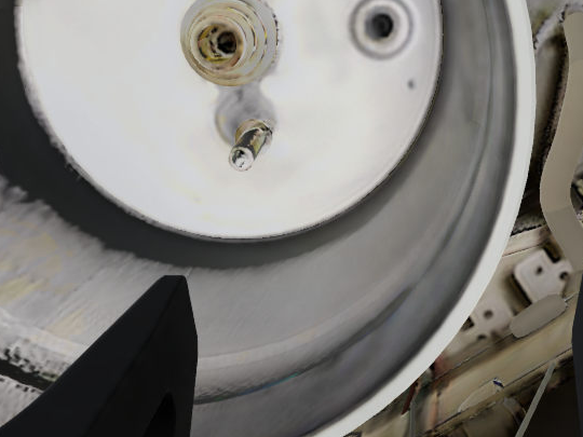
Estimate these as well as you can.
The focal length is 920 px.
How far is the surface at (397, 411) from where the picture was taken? 36.1 centimetres
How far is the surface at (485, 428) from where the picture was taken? 32.0 centimetres
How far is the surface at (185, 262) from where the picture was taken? 31.1 centimetres
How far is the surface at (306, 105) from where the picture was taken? 32.6 centimetres
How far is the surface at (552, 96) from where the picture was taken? 37.0 centimetres
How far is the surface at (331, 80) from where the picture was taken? 32.2 centimetres
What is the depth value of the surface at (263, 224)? 33.8 centimetres
